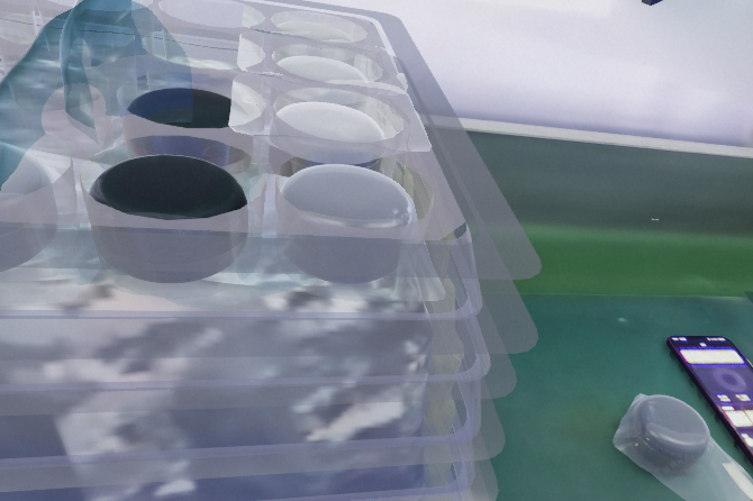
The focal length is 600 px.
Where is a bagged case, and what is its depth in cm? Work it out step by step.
Location: (680, 429)
Opposite edges: (668, 488), (710, 432)
Apparent span = sqrt((710 - 668)^2 + (488 - 432)^2) = 70 px
Real span ≈ 5.4 cm
Depth = focal length * real span / apparent span = 600 * 5.4 / 70 = 46.3 cm
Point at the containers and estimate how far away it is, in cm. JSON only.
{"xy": [348, 120], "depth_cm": 30.0}
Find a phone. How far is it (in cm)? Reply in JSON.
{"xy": [749, 395], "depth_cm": 52.4}
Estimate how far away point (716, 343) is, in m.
0.577
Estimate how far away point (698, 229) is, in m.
0.782
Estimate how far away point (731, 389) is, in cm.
52.7
